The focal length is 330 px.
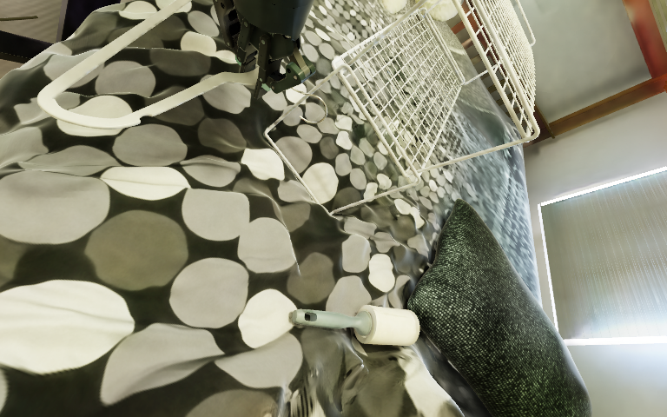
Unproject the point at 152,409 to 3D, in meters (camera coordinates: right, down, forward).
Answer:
(-0.163, 0.181, 0.296)

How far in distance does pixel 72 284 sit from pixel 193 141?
0.779ft

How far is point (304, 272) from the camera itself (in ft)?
1.741

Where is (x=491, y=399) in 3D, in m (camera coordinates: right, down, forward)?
(0.360, 0.433, 0.746)

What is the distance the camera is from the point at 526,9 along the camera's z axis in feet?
5.468

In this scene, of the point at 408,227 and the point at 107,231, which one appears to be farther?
the point at 408,227

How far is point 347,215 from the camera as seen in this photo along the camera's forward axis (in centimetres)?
67.9

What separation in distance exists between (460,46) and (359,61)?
1078mm

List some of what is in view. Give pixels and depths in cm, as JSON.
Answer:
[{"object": "lint roller", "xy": [379, 327], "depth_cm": 52.6}, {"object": "white wire rack", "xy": [369, 101], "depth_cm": 52.0}, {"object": "white hanger", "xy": [63, 115], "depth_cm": 26.8}, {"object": "wire shelf", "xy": [529, 60], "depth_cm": 66.9}, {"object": "dark pillow", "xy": [497, 301], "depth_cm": 72.8}]

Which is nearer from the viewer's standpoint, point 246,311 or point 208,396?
point 208,396

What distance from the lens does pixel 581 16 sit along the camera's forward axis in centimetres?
162.2

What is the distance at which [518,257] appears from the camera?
49.55 inches

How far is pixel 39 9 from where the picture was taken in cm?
112.2

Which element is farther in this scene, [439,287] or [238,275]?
[439,287]

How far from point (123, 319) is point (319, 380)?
0.247 m

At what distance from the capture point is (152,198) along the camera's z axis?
39.7cm

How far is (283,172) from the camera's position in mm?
590

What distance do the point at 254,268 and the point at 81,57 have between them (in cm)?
40.5
